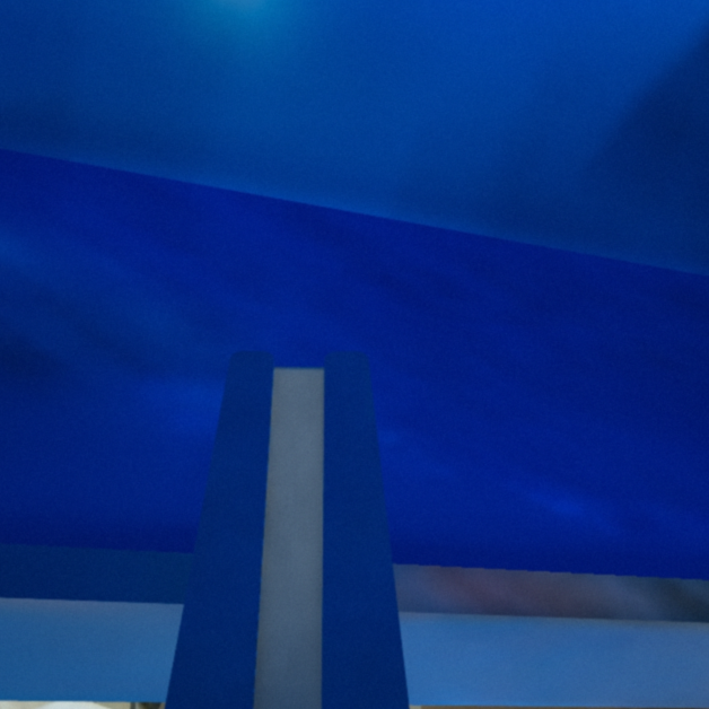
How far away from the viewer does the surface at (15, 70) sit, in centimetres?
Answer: That's 25.8cm.
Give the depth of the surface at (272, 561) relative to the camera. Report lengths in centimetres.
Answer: Depth: 7.9cm.
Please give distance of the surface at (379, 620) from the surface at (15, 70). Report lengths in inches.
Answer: The distance is about 9.0in.
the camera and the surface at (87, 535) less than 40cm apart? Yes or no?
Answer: yes
